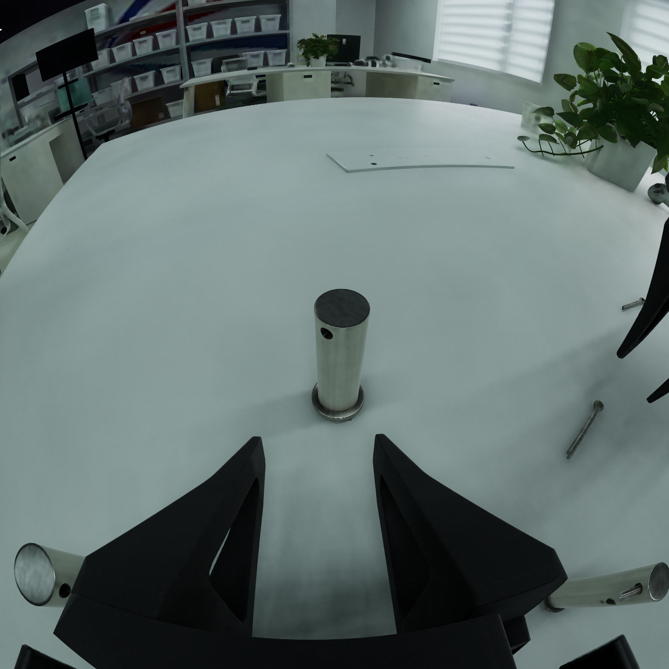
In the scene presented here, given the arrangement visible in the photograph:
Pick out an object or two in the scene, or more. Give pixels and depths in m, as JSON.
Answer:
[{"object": "wide silver metal pin", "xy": [348, 314], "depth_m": 0.111}, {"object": "green plant", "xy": [625, 140], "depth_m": 0.403}]

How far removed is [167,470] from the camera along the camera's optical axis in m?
0.132

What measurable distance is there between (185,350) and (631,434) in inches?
11.13

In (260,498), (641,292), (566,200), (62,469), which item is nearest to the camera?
(260,498)

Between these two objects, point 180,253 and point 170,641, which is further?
point 180,253

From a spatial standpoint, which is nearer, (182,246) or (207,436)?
(207,436)

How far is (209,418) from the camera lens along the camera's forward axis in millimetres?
152

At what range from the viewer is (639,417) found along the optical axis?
14.6 centimetres

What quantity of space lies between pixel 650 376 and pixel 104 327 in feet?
1.336

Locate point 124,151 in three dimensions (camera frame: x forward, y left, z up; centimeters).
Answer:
(50.4, 43.5, 37.7)

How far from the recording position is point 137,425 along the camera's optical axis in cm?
14.6

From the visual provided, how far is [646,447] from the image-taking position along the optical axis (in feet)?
0.431

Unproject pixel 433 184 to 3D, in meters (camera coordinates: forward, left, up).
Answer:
(0.340, -0.114, 0.173)

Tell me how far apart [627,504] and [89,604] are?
0.734 ft

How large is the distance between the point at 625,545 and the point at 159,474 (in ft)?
0.799

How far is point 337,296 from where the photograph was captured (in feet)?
0.381

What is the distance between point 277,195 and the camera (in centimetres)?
31.0

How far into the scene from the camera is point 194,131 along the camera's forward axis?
1.773ft
